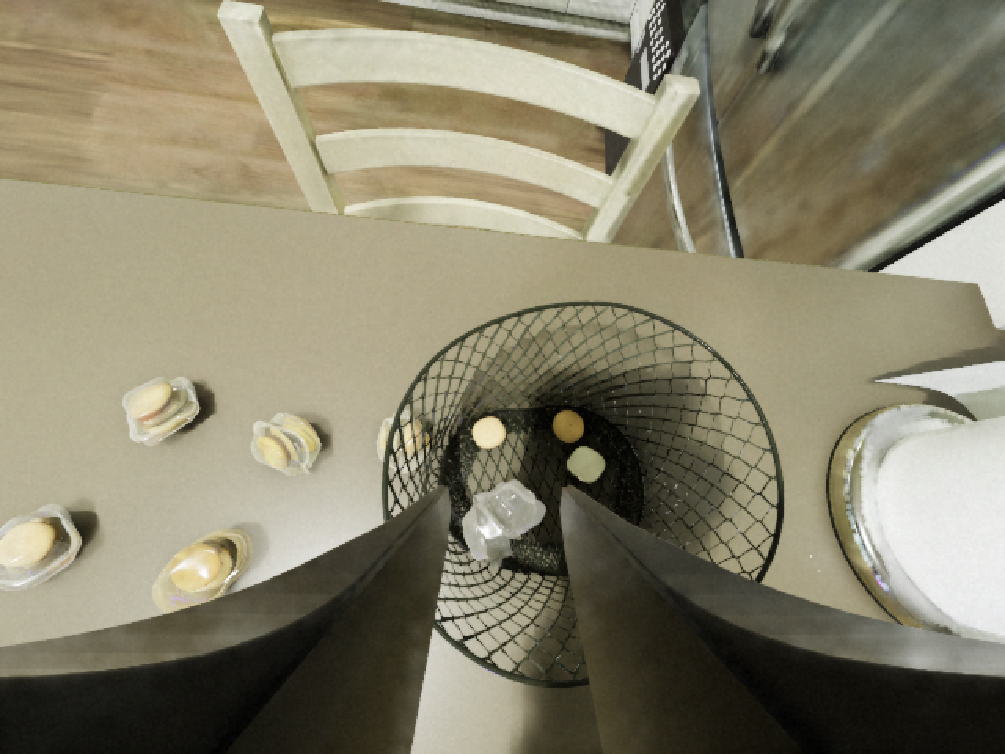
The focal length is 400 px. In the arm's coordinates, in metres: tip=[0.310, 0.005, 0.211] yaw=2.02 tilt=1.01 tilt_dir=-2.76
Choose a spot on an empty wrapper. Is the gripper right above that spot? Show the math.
Empty wrapper: pixel (489, 544)
Going straight down, the gripper lands at: (476, 509)
Gap right in the image ≈ 0.009 m
Gap up in the image ≈ -0.022 m
Image right, in the arm's axes = (cos(yaw), sin(yaw)) = (cos(2.02), sin(2.02)) = (-0.434, 0.901)
Image up, in the arm's axes = (-sin(yaw), cos(yaw)) = (-0.901, -0.434)
Move = gap right · image right + gap up · image up = 0.009 · (-0.434, 0.901) + (-0.022) · (-0.901, -0.434) = (0.016, 0.018) m
New position = tip + move = (0.310, 0.005) + (0.016, 0.018) = (0.326, 0.023) m
Length of the move = √(0.016² + 0.018²) = 0.024 m
Lined up (within 0.02 m)? 0.024 ≥ 0.02, so no
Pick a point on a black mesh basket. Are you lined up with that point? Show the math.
Black mesh basket: pixel (613, 429)
Going straight down, the gripper lands at: (476, 509)
Gap right in the image ≈ 0.104 m
Gap up in the image ≈ 0.060 m
Image right, in the arm's axes = (cos(yaw), sin(yaw)) = (cos(2.02), sin(2.02)) = (-0.434, 0.901)
Image up, in the arm's axes = (-sin(yaw), cos(yaw)) = (-0.901, -0.434)
Move = gap right · image right + gap up · image up = 0.104 · (-0.434, 0.901) + 0.060 · (-0.901, -0.434) = (-0.099, 0.068) m
New position = tip + move = (0.310, 0.005) + (-0.099, 0.068) = (0.211, 0.073) m
Length of the move = √((-0.099)² + 0.068²) = 0.120 m
Lined up (within 0.02 m)? 0.120 ≥ 0.02, so no
